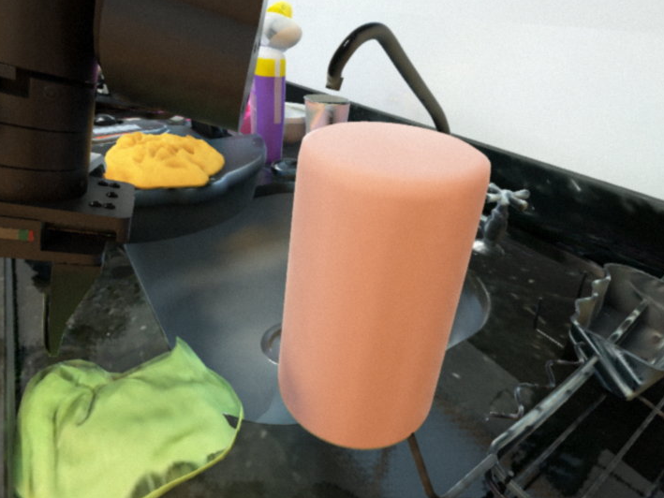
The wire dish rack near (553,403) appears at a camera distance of 250 millimeters.
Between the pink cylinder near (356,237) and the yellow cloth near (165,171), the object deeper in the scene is the yellow cloth.
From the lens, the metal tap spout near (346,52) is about 371 millimeters away.
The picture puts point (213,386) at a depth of 294 millimeters.
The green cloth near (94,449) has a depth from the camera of 232 millimeters.
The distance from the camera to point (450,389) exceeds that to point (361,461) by 55 millimeters.
